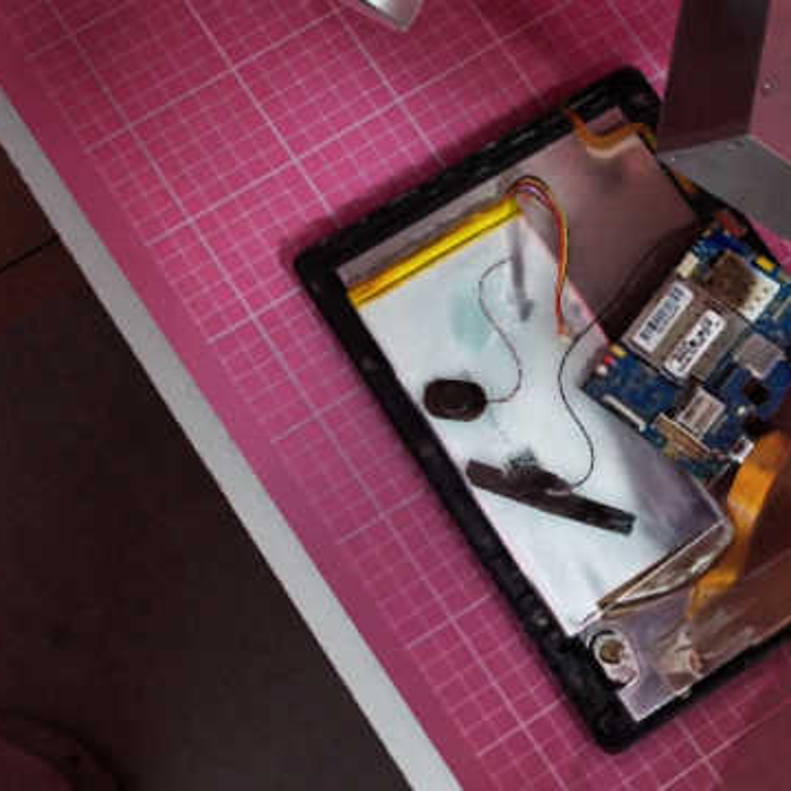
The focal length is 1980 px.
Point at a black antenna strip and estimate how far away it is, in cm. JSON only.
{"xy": [537, 486], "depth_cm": 78.4}
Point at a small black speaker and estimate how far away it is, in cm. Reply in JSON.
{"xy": [451, 394], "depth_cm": 79.1}
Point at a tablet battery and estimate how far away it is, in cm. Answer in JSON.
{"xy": [425, 348], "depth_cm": 80.2}
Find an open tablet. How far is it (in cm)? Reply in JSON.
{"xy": [778, 574], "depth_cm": 78.5}
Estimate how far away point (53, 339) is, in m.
1.150
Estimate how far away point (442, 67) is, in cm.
85.0
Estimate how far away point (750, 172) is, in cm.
69.4
